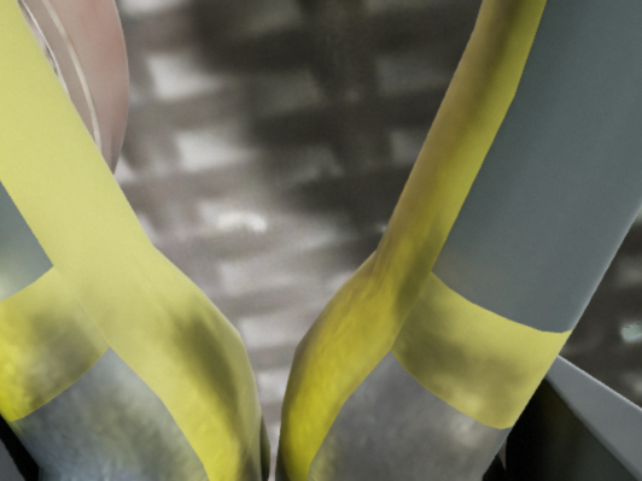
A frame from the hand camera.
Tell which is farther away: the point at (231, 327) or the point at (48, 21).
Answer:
the point at (48, 21)
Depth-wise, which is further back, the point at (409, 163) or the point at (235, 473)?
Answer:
the point at (409, 163)
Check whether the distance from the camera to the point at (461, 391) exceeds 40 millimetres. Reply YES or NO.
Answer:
YES
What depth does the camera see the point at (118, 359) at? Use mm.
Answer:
approximately 62 millimetres
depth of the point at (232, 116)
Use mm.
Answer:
approximately 165 millimetres
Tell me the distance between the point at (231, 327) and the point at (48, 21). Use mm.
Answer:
approximately 53 millimetres
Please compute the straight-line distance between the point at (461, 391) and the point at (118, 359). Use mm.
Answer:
approximately 25 millimetres
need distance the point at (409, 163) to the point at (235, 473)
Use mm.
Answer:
approximately 108 millimetres
